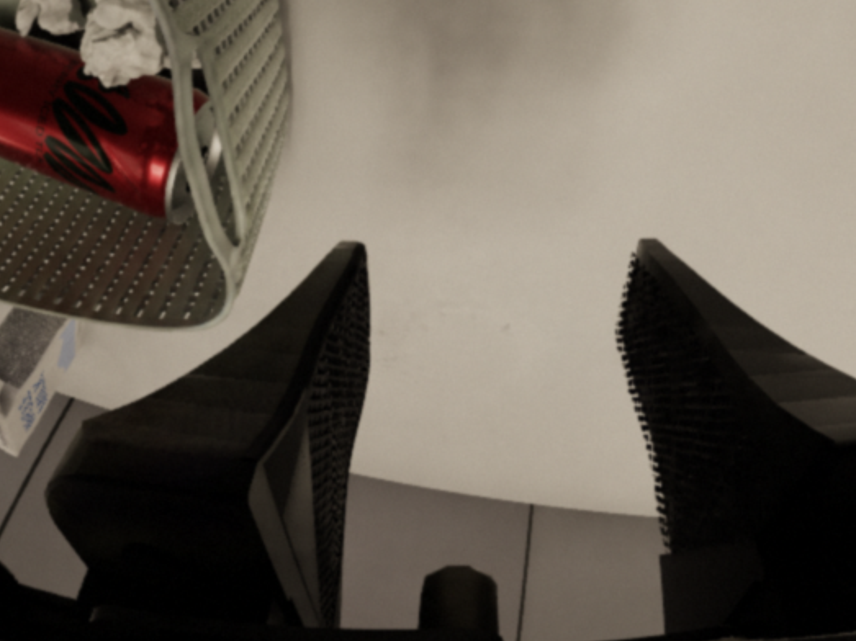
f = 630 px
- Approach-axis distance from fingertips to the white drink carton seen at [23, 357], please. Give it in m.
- 0.132 meters.
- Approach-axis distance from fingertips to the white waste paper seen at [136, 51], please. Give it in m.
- 0.095 meters.
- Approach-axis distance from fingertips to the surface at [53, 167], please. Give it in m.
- 0.102 meters.
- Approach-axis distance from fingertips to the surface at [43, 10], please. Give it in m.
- 0.126 meters.
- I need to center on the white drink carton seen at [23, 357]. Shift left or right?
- Left.
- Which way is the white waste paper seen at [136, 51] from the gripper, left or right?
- Left.
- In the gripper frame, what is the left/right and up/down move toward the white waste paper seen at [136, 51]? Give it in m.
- Left by 0.117 meters; up by 0.030 meters.
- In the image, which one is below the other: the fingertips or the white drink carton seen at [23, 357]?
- The white drink carton seen at [23, 357].
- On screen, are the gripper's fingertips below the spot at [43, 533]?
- No.
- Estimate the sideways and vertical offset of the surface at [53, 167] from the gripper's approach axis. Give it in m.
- Left by 0.173 meters; down by 0.015 meters.
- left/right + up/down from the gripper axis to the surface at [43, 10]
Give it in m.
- Left by 0.179 meters; up by 0.046 meters.
